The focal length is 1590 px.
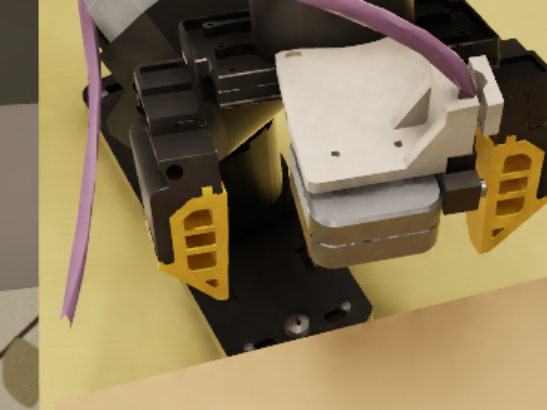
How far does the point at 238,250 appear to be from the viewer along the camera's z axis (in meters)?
0.735

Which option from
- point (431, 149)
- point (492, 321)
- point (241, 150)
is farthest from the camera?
point (241, 150)

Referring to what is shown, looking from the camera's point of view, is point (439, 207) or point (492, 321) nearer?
point (439, 207)

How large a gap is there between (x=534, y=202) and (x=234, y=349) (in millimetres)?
173

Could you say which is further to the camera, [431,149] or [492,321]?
[492,321]

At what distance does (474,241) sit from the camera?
60.8cm

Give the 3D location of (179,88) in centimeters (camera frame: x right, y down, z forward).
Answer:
(-3.4, -4.2, 56.8)

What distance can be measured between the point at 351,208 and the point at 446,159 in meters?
0.033

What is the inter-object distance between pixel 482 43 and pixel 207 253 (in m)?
0.129

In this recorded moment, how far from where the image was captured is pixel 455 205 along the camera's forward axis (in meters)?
0.491

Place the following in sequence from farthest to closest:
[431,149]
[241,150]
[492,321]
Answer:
[241,150], [492,321], [431,149]

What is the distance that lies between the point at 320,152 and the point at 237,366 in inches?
4.46

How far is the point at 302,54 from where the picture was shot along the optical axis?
528 millimetres

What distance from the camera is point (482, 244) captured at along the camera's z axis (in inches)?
23.56

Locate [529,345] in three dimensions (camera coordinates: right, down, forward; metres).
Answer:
(0.092, 0.050, 0.566)

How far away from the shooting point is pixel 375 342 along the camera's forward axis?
1.873 feet

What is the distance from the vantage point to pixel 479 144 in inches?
22.62

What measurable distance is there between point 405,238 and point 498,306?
99mm

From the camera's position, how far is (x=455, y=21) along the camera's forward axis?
565 mm

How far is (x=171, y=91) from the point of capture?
0.568 metres

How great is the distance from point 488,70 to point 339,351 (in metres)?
0.138

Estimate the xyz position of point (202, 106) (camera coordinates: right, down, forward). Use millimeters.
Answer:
(-24, -34, 551)
